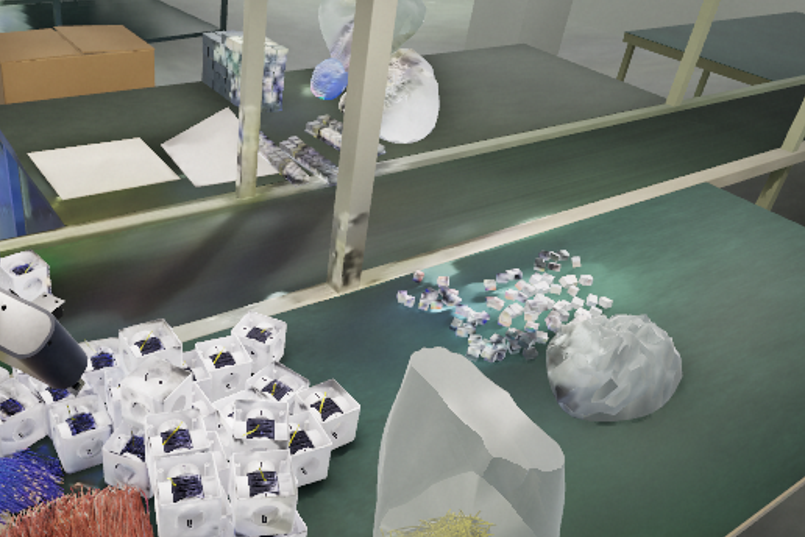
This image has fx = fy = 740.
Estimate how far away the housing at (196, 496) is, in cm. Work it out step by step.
True size ~ 8.4 cm
Endpoints: (154, 502), (221, 493)
Size in pixels = sqrt((221 - 154)**2 + (502 - 493)**2) = 68 px
Distance from the camera = focal length * true size / size in pixels = 740 * 8.4 / 68 = 91.4 cm
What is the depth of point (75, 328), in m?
1.42
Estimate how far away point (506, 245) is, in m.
1.80
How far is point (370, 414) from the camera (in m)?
1.26
